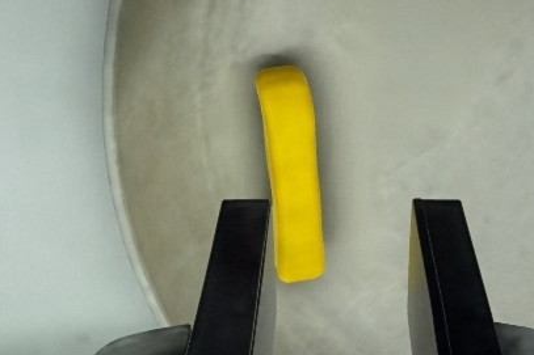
<question>Vertical offset of pixel (71,299) w.r.t. gripper axis, tool frame. (in cm) Roughly is fine.</question>
<answer>Down 7 cm</answer>
<question>Distance the end effector must still advance to draw level with pixel (96,143) (cm)? Roughly is fine.</question>
<answer>8 cm</answer>
<question>quick check: pixel (96,143) left or right of the tool tip</question>
<answer>Left</answer>
<question>Side offset from my fingertips to pixel (71,299) (cm)? Roughly is fine.</question>
<answer>Left 7 cm</answer>
<question>Measured only along the gripper's pointing direction, how far away from the fingertips is pixel (71,299) (cm)? Roughly is fine.</question>
<answer>8 cm</answer>
